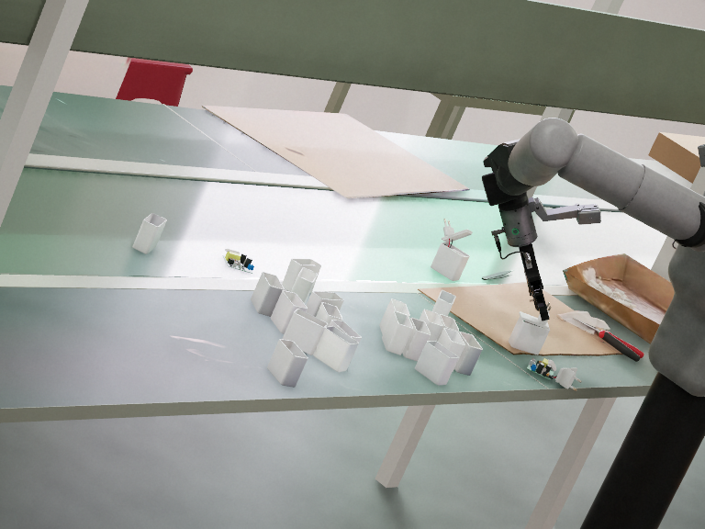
Between the white cloth at (587, 316) and the empty white casing at (299, 332), the object deeper in the scene is the white cloth.
Measured in 3D, the distance from the white cloth at (587, 316) to the point at (222, 277) is 0.95m.
From where the picture was taken, the point at (333, 118) is about 5.54m away.
Seen from the camera, of the cardboard sheet at (376, 165) and the point at (66, 185) the further one is the cardboard sheet at (376, 165).
